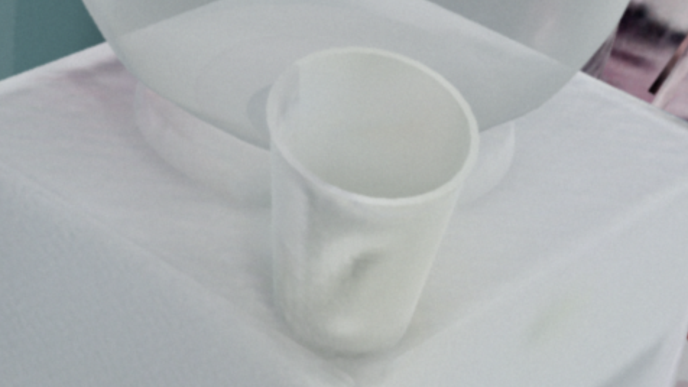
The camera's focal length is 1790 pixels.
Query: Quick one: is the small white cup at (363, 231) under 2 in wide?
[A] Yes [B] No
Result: [B]
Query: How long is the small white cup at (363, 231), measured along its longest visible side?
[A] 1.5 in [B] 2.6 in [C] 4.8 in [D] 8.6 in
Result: [C]
